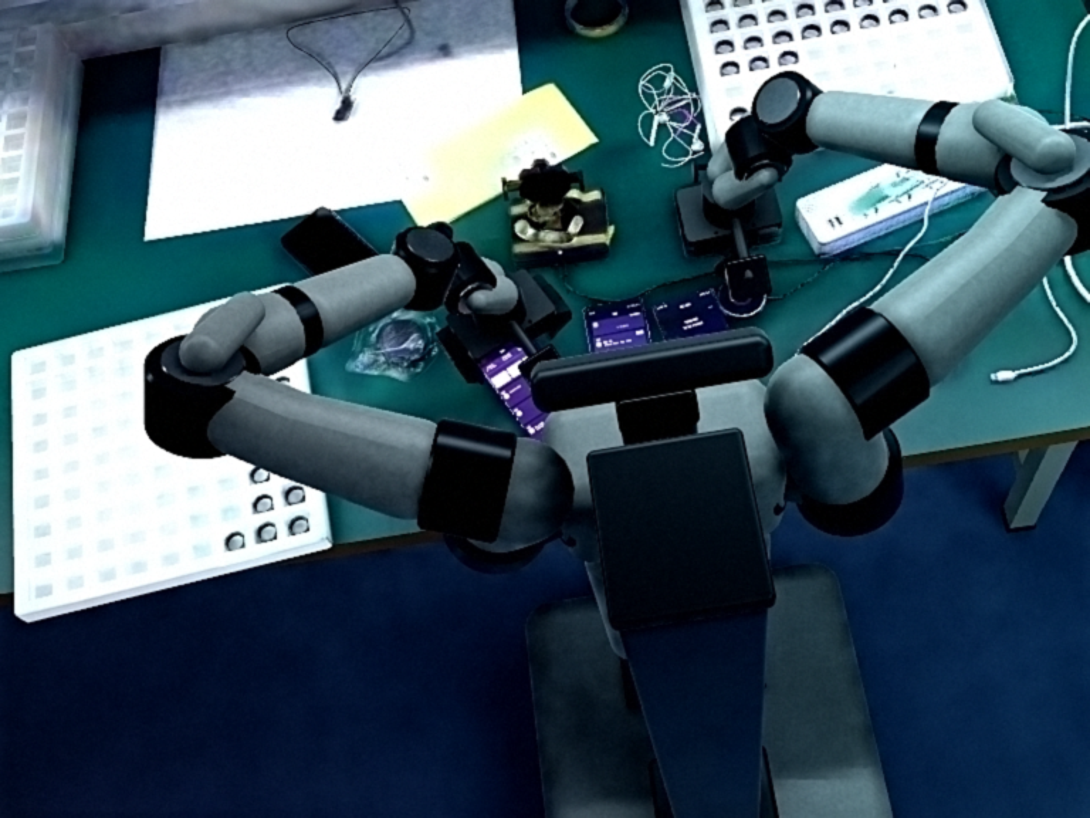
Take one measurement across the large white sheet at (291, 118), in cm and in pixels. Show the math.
Real size ≈ 49.9 cm
Opposite edges: (153, 141), (520, 81)
Size in pixels = √((520 - 153)² + (141 - 81)²) = 372 px
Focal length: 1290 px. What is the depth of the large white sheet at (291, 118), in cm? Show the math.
Distance = focal length × real size / size in pixels = 1290 × 49.9 / 372 = 173.0 cm
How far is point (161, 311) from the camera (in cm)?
160.2
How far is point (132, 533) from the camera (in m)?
1.456
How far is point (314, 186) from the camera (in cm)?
165.5
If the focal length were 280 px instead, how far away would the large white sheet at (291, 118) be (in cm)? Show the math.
Distance = focal length × real size / size in pixels = 280 × 49.9 / 372 = 37.6 cm
